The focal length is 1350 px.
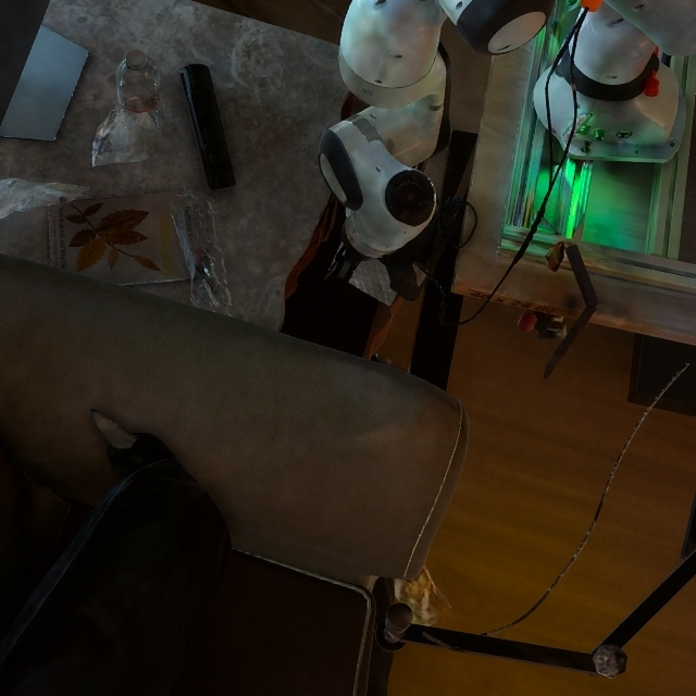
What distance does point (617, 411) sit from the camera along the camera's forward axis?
262.4cm

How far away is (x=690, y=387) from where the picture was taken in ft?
8.11

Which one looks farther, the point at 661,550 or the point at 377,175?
the point at 661,550

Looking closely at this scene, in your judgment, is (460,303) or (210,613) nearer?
(210,613)

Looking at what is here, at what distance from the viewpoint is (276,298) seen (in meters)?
2.04

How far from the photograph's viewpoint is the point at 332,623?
2.02m

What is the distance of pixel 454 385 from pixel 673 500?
0.47m

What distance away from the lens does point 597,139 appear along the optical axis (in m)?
1.91

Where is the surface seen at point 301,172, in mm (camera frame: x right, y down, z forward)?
(-72, -275, 2118)

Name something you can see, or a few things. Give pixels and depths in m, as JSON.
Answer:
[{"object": "black remote control", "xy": [202, 96], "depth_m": 2.112}, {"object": "clear plastic water bottle", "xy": [136, 88], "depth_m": 1.956}, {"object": "crumpled clear plastic wrap", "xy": [193, 208], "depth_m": 2.032}, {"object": "dark pillow", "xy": [116, 575], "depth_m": 1.693}, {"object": "translucent plastic wrapping", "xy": [26, 190], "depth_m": 2.022}]

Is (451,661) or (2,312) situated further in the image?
(451,661)

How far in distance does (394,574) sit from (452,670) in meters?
0.56

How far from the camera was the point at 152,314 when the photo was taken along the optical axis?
1864 mm

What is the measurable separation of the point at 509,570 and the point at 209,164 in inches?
37.67

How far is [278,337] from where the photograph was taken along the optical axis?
1.90m

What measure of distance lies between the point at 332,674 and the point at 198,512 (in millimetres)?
399

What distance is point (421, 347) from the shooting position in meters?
2.51

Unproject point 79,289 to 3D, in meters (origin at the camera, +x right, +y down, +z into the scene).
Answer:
(-0.370, -0.080, 1.869)
